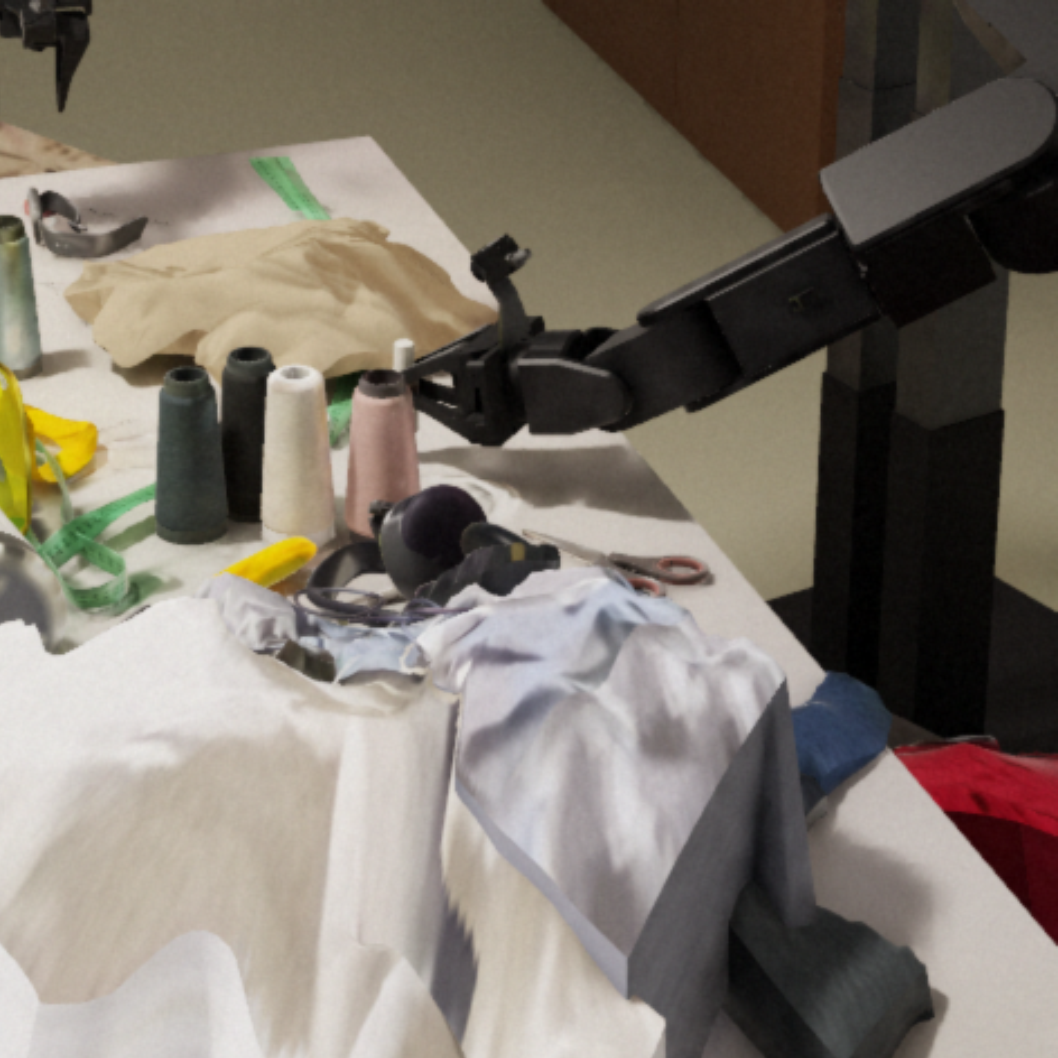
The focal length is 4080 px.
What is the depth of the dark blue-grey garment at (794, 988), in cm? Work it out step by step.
Actual span ≈ 10.6 cm
Edges: (728, 963), (908, 1031)
Apparent span = √((908 - 728)² + (1031 - 963)²) = 192 px
Depth = focal length × actual span / apparent span = 4080 × 10.6 / 192 = 225.2 cm
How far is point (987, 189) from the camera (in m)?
2.704
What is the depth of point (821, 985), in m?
2.240
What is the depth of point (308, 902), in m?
2.120
